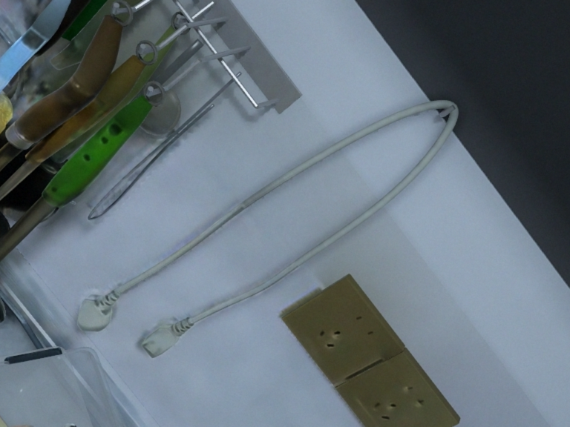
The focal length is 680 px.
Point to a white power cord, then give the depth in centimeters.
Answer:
(251, 199), 62.1 centimeters

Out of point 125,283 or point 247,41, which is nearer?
point 247,41

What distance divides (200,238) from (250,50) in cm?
18.6

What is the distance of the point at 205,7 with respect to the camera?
0.57m

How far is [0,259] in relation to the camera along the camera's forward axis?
627mm

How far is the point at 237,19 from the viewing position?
576 mm

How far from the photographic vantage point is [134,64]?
1.688 feet

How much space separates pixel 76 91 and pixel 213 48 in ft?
0.36

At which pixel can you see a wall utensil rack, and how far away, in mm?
(276, 85), 582 mm

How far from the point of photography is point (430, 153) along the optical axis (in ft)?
1.79

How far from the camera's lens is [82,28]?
2.011ft

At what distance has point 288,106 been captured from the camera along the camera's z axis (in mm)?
584

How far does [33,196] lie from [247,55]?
29.4 cm

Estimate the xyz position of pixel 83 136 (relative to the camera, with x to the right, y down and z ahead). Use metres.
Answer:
(-0.186, -0.071, 0.639)

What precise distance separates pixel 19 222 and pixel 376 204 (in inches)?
12.10

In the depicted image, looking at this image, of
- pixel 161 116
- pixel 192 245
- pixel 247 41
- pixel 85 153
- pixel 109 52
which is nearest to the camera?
pixel 109 52

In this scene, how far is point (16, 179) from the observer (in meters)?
0.60

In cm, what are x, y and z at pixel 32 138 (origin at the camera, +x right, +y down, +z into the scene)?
(-20.3, -6.0, 55.7)

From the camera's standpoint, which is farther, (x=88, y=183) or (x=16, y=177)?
(x=16, y=177)

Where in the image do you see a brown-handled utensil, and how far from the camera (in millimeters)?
(90,71), 509 millimeters
